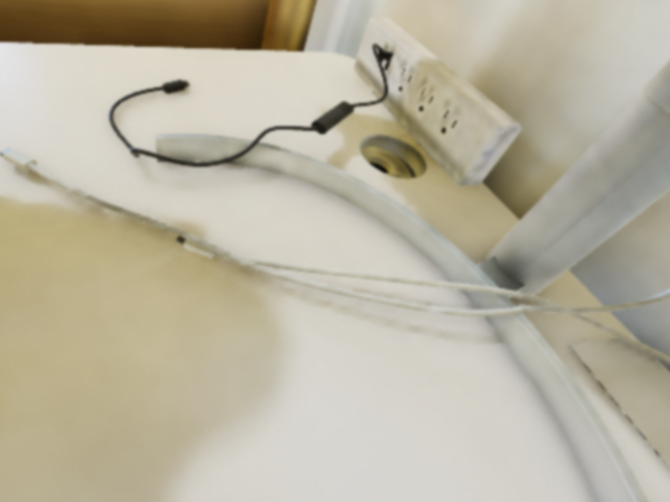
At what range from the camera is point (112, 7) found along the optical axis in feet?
1.29

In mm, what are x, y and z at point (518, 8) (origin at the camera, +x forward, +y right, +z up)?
(341, 152, 216)

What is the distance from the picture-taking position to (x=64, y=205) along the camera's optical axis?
226mm

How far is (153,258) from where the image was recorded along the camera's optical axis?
0.23m

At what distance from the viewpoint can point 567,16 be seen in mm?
313

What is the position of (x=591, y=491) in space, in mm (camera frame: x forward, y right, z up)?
(233, 123, -117)

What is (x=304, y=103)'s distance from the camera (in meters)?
0.40

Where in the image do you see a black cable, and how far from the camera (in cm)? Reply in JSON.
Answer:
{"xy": [323, 127], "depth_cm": 31.0}

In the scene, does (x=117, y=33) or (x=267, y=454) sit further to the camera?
(x=117, y=33)

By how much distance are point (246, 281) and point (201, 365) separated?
5.9 centimetres

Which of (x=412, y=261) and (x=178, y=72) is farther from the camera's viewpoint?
(x=178, y=72)

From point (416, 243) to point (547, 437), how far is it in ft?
0.44

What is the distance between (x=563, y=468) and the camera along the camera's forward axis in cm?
23.6

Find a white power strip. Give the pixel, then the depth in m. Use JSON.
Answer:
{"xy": [452, 136], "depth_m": 0.360}

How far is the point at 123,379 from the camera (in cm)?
18.2

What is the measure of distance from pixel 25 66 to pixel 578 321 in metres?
0.51

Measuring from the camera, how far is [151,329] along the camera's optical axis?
0.657 feet

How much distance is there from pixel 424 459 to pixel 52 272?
0.23 m
